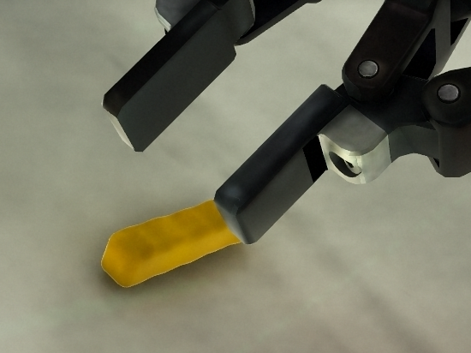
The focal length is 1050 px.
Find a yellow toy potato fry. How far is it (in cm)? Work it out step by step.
Location: (190, 225)
Edge pixels: (156, 217), (176, 267)
Span in the image = √((176 - 156)² + (267 - 217)²) = 54 px
True span ≈ 1.5 cm
Depth = focal length × true span / span in the image = 1050 × 1.5 / 54 = 29.2 cm
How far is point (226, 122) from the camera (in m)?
0.36
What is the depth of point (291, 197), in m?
0.25
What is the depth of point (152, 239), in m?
0.28
